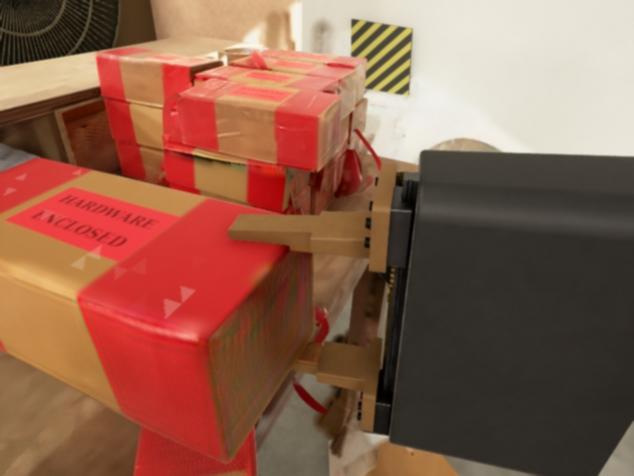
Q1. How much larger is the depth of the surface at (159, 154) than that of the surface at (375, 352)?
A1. 49.4cm

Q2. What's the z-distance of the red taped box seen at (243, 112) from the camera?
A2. 48.3cm

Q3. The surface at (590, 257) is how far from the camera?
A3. 12.7cm

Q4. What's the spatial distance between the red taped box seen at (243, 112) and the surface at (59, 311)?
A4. 36.4cm

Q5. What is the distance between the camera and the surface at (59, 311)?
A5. 16.2cm

